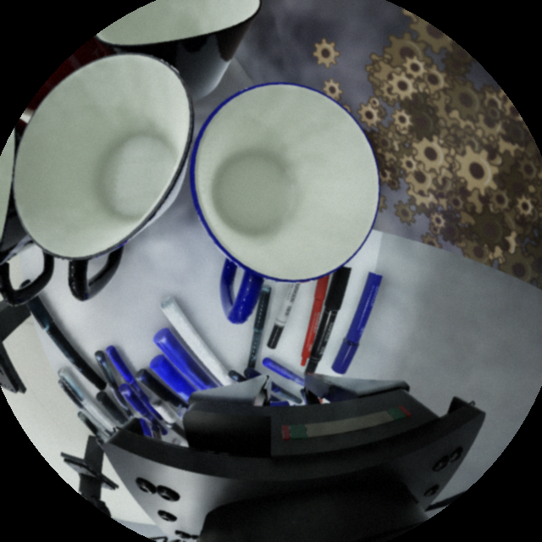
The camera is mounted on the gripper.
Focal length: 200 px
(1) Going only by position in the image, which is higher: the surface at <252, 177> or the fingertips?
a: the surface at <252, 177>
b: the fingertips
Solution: a
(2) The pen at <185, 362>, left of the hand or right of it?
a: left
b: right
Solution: a
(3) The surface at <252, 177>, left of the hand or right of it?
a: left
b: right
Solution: a
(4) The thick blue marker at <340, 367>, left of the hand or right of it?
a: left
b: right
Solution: b
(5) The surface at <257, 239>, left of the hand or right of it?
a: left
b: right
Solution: a
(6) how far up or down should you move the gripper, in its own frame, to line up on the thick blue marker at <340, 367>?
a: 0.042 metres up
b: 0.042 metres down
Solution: b
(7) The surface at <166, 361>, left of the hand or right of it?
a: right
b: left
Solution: b
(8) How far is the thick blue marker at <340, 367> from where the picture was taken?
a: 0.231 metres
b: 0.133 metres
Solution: a
